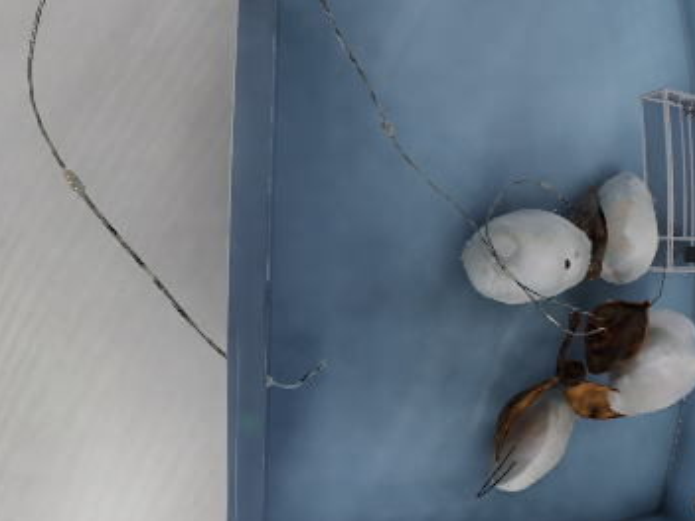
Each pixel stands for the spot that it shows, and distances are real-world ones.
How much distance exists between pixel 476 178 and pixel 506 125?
23mm

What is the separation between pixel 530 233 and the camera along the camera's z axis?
0.15 metres

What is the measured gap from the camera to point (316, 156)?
161mm

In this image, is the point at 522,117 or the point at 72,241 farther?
the point at 522,117

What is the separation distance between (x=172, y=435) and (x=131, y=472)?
21mm

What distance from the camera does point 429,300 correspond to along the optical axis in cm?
17.2

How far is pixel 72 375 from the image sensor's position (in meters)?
0.15

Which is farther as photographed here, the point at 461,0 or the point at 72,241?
the point at 461,0

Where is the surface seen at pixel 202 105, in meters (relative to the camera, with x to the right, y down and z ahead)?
(-0.044, -0.048, 0.154)

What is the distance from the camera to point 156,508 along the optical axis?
158mm

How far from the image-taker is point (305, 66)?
15.8cm

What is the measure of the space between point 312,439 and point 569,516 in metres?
0.12

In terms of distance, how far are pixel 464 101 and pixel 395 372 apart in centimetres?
9.3

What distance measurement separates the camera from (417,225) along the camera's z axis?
169 millimetres

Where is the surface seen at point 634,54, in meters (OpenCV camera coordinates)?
(0.123, -0.083, 0.188)

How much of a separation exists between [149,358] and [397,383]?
81 mm

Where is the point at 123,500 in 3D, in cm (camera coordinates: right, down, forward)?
(-7.3, 8.3, 15.5)

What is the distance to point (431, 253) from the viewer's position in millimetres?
171

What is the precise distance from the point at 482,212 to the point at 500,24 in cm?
6.9

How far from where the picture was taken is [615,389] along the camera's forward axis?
0.510ft
